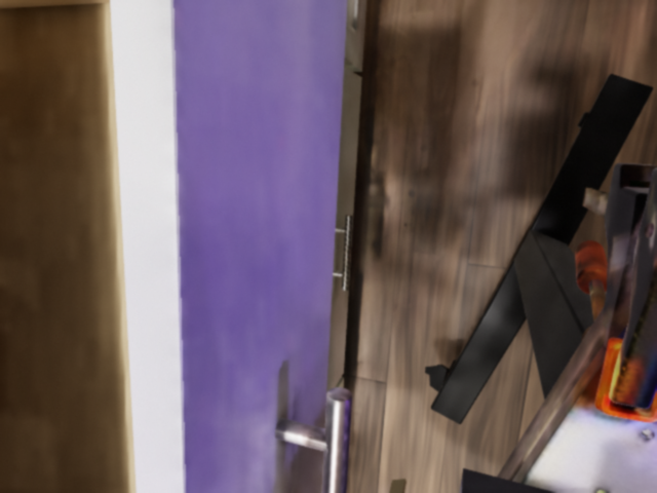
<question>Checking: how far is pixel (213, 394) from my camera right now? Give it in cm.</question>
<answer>15.8 centimetres.</answer>
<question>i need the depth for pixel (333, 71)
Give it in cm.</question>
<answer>24.0 centimetres.</answer>
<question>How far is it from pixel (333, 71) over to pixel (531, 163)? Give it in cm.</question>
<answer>77.2 centimetres.</answer>
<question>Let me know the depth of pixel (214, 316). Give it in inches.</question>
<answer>6.0 inches.</answer>
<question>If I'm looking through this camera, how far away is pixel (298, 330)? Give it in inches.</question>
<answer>9.2 inches.</answer>
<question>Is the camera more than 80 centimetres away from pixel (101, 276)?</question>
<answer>No.</answer>
